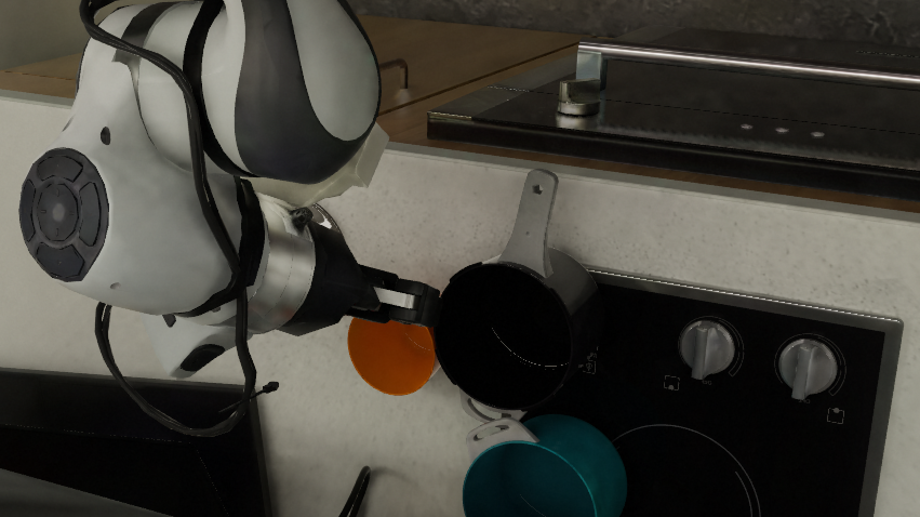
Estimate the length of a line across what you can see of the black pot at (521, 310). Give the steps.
Real size ≈ 11.7 cm
Opposite edges: (471, 264), (592, 354)
Size in pixels = √((592 - 471)² + (354 - 264)²) = 151 px
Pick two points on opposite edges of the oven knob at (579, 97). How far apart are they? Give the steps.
Real size ≈ 3.8 cm
Opposite edges: (557, 97), (600, 97)
Size in pixels = 600 - 557 = 43 px
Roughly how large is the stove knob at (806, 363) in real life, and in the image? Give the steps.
Real size ≈ 4.2 cm
Opposite edges: (795, 340), (820, 392)
Size in pixels = √((820 - 795)² + (392 - 340)²) = 58 px
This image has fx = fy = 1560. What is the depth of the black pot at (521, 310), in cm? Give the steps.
Depth = focal length × real size / size in pixels = 1560 × 11.7 / 151 = 120.9 cm
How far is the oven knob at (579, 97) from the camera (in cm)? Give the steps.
Depth = focal length × real size / size in pixels = 1560 × 3.8 / 43 = 137.9 cm
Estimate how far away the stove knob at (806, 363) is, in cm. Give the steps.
Depth = focal length × real size / size in pixels = 1560 × 4.2 / 58 = 113.0 cm
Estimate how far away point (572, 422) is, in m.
1.216
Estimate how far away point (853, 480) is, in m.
1.145
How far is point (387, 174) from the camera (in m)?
1.254
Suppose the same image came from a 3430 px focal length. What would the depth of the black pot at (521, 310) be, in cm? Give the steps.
Depth = focal length × real size / size in pixels = 3430 × 11.7 / 151 = 265.8 cm
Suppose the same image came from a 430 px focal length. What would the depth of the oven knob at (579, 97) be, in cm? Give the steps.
Depth = focal length × real size / size in pixels = 430 × 3.8 / 43 = 38.0 cm
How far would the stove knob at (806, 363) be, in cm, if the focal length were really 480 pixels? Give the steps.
Depth = focal length × real size / size in pixels = 480 × 4.2 / 58 = 34.8 cm
